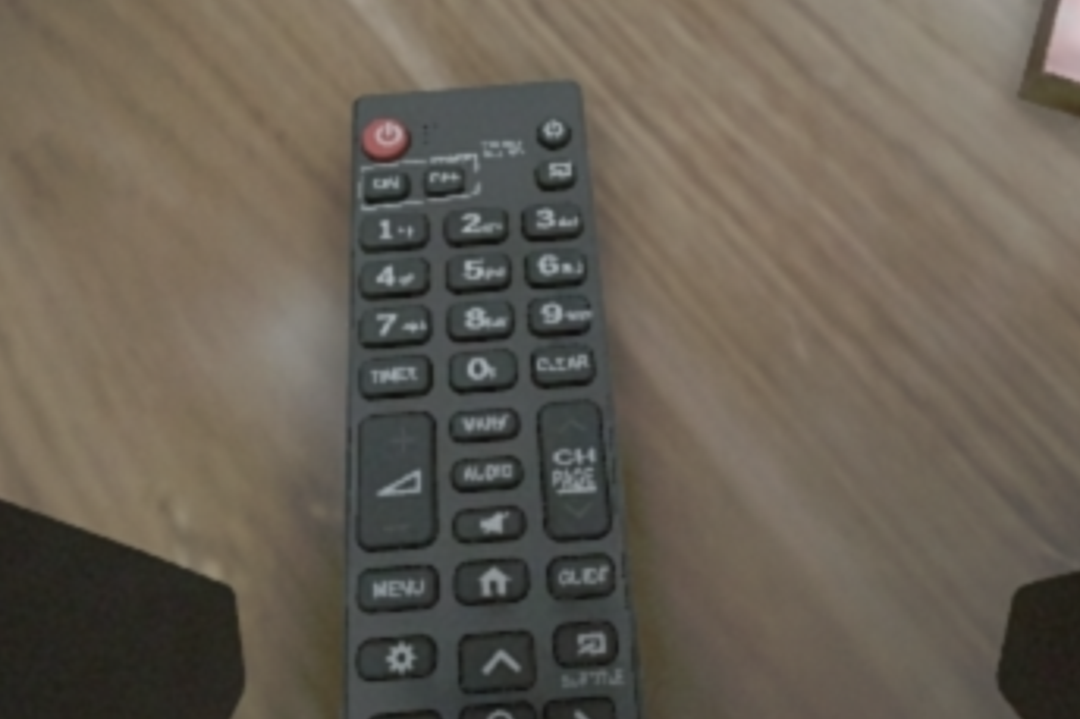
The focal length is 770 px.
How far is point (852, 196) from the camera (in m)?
0.150
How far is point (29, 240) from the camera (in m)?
0.151
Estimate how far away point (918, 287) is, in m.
0.145
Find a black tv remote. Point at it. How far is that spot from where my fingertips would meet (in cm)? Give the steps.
Where the fingertips would meet: at (623, 631), depth ≈ 7.5 cm
Black tv remote: at (541, 701), depth ≈ 10.8 cm
Forward = object depth − fingertip depth = 10.8 − 7.5 = 3.3 cm
Right of the fingertips ≈ -0.7 cm
Down from the fingertips ≈ 2.2 cm
Total distance = √(forward² + right² + down²) = √(3.3² + (-0.7)² + 2.2²) = 4.0 cm
